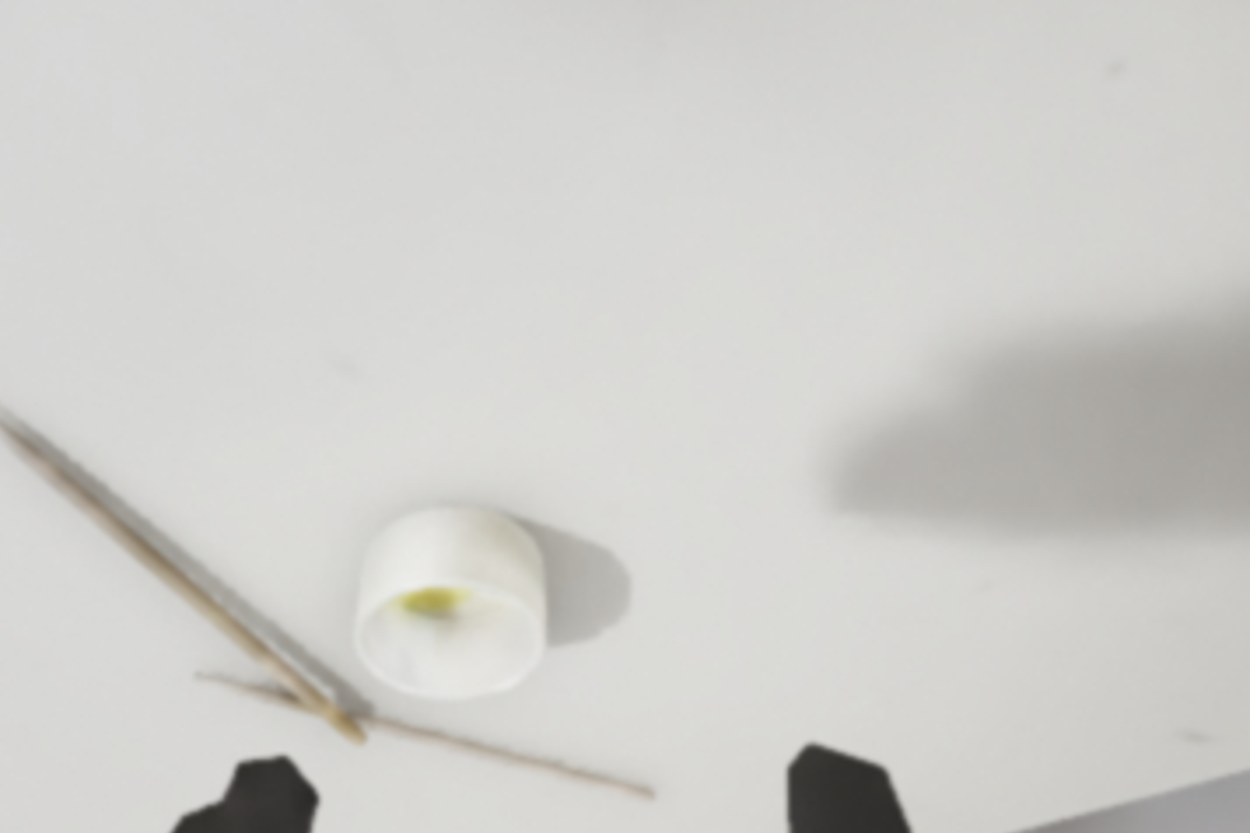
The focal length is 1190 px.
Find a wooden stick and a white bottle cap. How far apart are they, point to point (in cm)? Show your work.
Wooden stick: pixel (274, 666), depth ≈ 21.7 cm
White bottle cap: pixel (474, 607), depth ≈ 21.2 cm
Difference across the image ≈ 3.8 cm
Depth difference = 21.7 − 21.2 = 0.5 cm
Total distance = √(difference across the image² + depth difference²) = √(3.8² + 0.5²) = 3.8 cm
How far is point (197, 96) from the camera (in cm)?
15.3
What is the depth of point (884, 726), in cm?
23.7
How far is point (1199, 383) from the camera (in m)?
0.18
